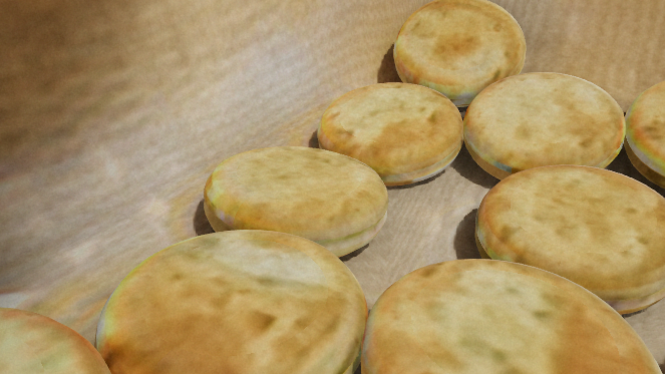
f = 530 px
The 3D distance between the spot at 85,232 and the spot at 70,33 comes to 0.10 m.
Comparing the spot at 488,33 and the spot at 297,327, the more distant object is the spot at 488,33.
Relative to the camera, the spot at 646,297 sits at a depth of 0.20 m.
As the crow flies, the spot at 488,33 to the spot at 135,138 is 0.24 m.
